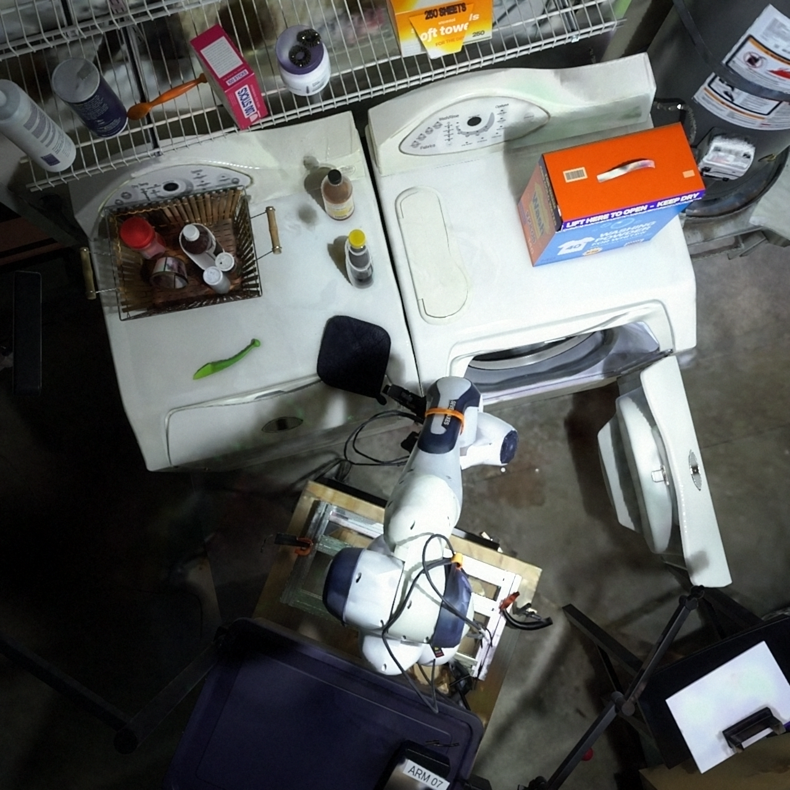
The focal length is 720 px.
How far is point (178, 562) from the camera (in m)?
2.52
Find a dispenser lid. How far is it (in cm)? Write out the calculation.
Position in the image: (417, 240)
Edges: (409, 195), (449, 315)
Span in pixels = √((449 - 409)² + (315 - 195)²) = 126 px
True span ≈ 30.4 cm
Distance = focal length × true span / span in pixels = 720 × 30.4 / 126 = 173.7 cm
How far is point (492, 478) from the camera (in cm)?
255.3
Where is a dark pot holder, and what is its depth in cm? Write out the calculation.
Position in the image: (349, 344)
Edges: (348, 391), (369, 322)
Span in pixels = √((369 - 348)² + (391 - 322)²) = 72 px
True span ≈ 16.7 cm
Distance = focal length × true span / span in pixels = 720 × 16.7 / 72 = 167.0 cm
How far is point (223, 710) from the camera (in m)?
1.53
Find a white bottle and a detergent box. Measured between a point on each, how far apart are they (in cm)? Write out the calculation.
White bottle: pixel (30, 139), depth ≈ 127.1 cm
Detergent box: pixel (610, 189), depth ≈ 140.9 cm
Gap across the image ≈ 106.5 cm
Depth gap = 140.9 - 127.1 = 13.8 cm
Distance = √(gap across the image² + depth gap²) = √(106.5² + 13.8²) = 107.4 cm
